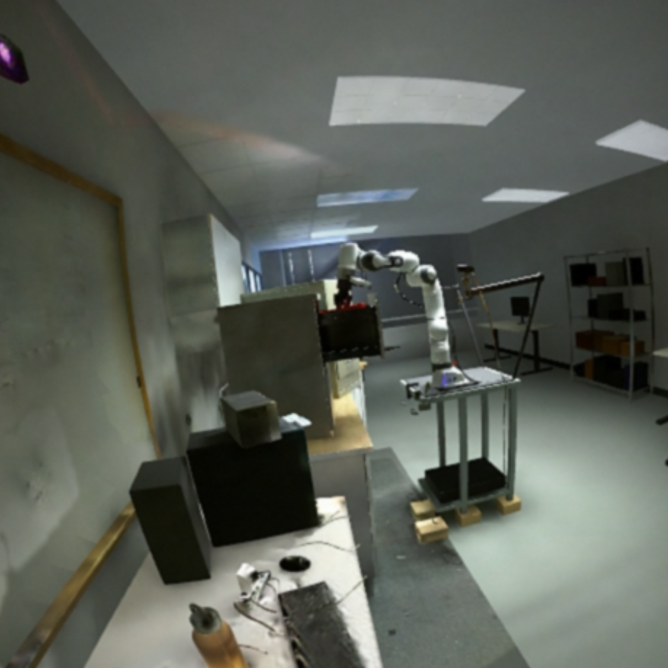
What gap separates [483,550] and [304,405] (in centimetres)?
139.4

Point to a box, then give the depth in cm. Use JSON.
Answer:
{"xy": [252, 416], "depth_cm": 108.2}

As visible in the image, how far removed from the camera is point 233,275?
2.484m

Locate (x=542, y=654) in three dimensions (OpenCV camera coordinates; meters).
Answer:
(0.904, 1.339, 0.991)

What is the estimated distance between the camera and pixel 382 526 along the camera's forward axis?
2279mm

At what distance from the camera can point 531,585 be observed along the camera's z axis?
1431 mm

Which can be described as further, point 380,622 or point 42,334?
point 380,622

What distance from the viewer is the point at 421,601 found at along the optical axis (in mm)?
1517

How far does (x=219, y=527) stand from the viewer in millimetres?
1127

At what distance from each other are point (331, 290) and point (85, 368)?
164.1 centimetres

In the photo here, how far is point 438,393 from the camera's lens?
203.2cm

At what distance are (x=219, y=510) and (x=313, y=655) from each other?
2.018 feet

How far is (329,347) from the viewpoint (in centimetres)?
170.7

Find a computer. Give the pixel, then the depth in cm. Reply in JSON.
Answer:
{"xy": [235, 514], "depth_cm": 114.3}

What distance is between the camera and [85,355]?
1019 mm

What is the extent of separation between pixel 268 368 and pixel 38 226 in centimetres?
114.1

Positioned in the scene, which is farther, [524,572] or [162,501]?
[524,572]

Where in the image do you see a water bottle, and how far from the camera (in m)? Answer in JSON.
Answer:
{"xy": [227, 659], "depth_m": 0.544}

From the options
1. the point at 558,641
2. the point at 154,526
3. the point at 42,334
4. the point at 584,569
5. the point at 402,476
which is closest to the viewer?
the point at 42,334

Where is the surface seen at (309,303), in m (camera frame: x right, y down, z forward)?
(-0.110, -0.136, 1.661)
